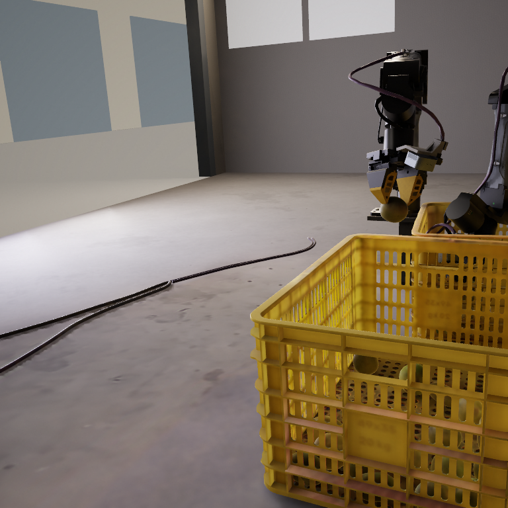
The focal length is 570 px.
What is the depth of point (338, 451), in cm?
74.5
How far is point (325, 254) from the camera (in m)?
1.010
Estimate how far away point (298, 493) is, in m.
0.781
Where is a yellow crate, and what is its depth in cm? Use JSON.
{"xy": [280, 435], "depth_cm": 78.0}
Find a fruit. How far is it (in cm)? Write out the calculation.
Position in the image: (395, 210)
Opposite edges: (384, 218), (404, 201)
Apparent size = √((404 - 384)² + (218 - 201)²) = 26 px
Actual size ≈ 5.0 cm
Distance = focal length · actual size / apparent size = 570 · 5.0 / 26 = 109.6 cm
